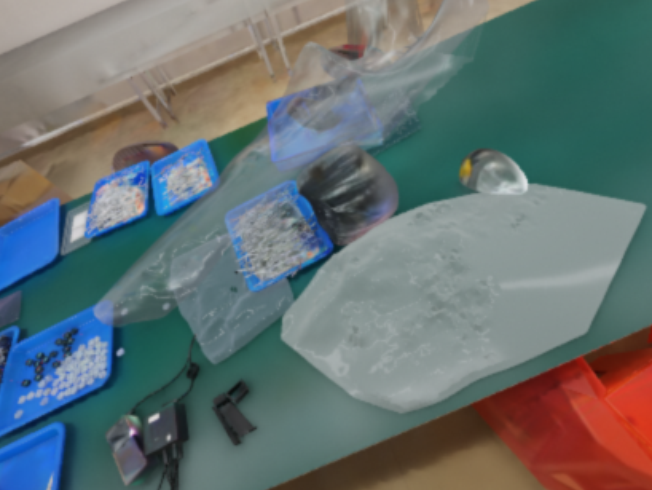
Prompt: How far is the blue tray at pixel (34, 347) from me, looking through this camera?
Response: The camera sees the blue tray at pixel (34, 347) at a depth of 92.4 centimetres.

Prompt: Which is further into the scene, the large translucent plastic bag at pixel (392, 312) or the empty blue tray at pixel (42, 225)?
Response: Between the large translucent plastic bag at pixel (392, 312) and the empty blue tray at pixel (42, 225), the one lying at greater depth is the empty blue tray.

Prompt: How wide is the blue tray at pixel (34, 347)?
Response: The real width of the blue tray at pixel (34, 347) is about 33.0 centimetres.

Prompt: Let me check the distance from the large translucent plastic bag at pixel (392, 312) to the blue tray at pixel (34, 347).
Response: The straight-line distance between the large translucent plastic bag at pixel (392, 312) and the blue tray at pixel (34, 347) is 106.2 centimetres.

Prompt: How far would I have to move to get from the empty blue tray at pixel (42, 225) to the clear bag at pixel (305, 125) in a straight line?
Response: Measured point to point, the empty blue tray at pixel (42, 225) and the clear bag at pixel (305, 125) are 122.6 centimetres apart.

